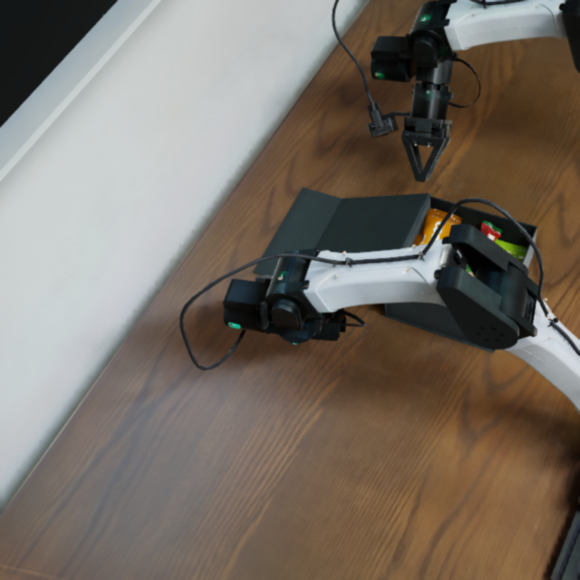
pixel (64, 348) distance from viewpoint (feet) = 5
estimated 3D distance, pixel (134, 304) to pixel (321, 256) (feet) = 2
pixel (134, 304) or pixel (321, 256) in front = pixel (321, 256)
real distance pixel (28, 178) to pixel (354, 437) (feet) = 2
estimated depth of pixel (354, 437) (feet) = 5
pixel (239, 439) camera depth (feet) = 5
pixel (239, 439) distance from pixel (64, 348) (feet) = 1
